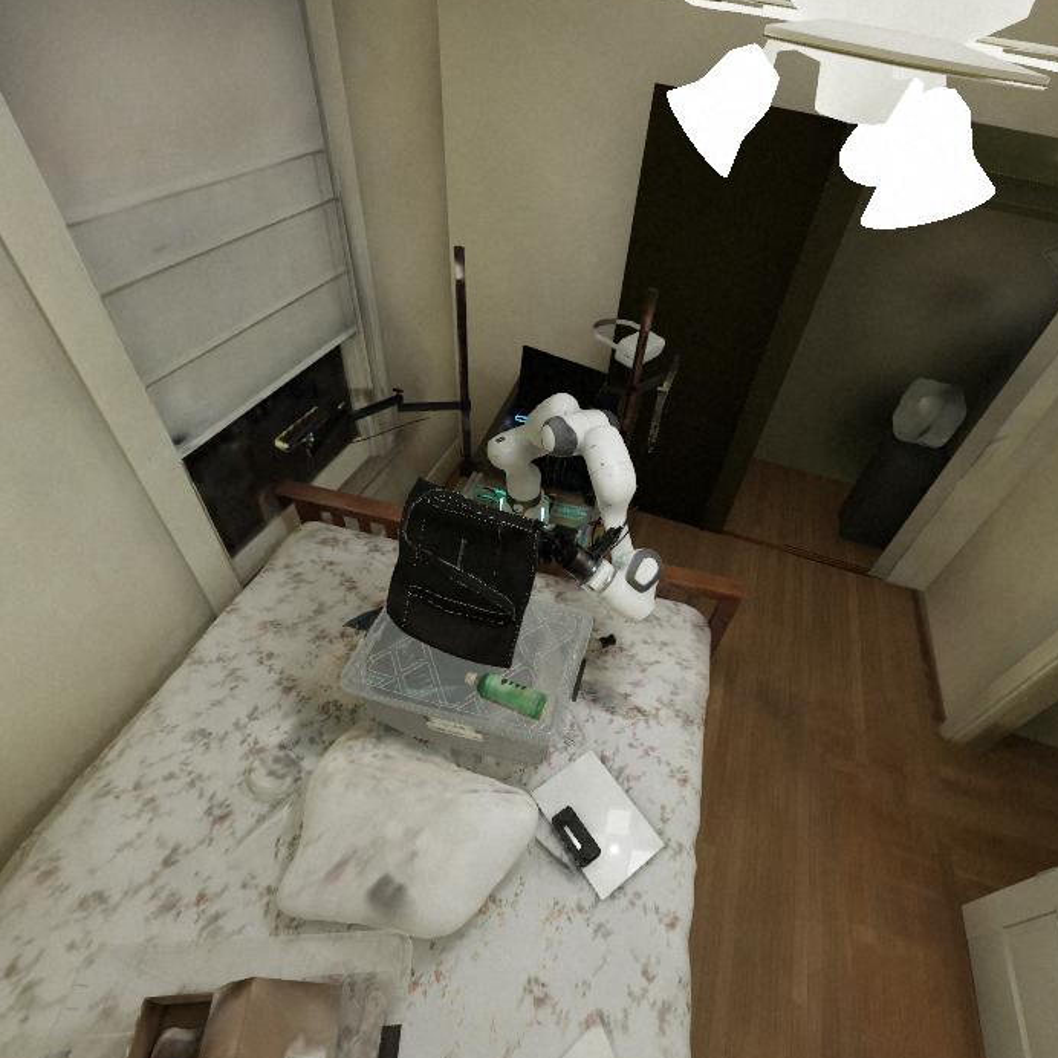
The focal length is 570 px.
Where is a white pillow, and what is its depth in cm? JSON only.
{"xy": [376, 826], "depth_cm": 122.6}
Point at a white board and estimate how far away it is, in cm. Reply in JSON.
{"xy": [595, 826], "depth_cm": 143.6}
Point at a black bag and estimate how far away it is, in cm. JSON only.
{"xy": [470, 607], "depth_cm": 133.7}
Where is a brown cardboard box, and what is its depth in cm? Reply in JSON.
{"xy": [269, 1034], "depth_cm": 96.5}
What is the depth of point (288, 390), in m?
1.999
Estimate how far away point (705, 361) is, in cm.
270.6
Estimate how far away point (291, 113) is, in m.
1.615
